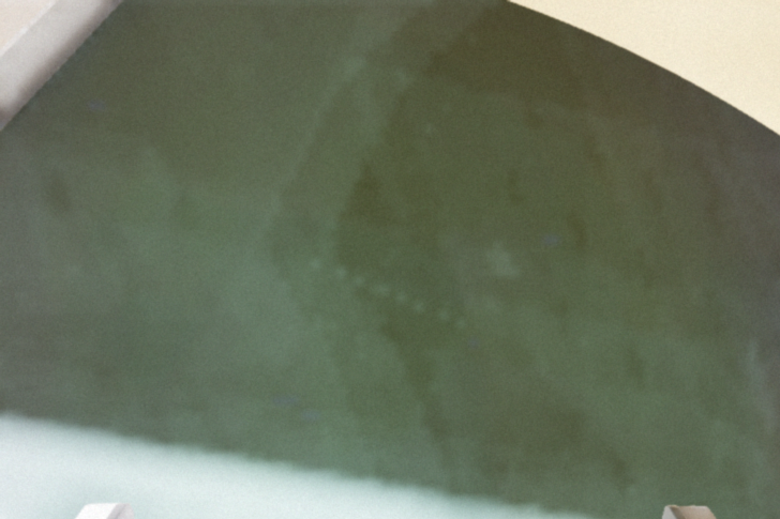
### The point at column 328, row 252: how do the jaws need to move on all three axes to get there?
Left: 2.3 cm, up: 2.4 cm, forward: 11.0 cm.

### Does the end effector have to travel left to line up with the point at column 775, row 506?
No.

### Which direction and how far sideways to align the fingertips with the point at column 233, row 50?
Left: 6.0 cm.

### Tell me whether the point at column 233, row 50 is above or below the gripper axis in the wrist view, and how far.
Up: 8.3 cm.

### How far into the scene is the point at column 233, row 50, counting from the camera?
28.4 cm.

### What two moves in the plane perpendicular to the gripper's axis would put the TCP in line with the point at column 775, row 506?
Right: 10.4 cm, down: 4.1 cm.

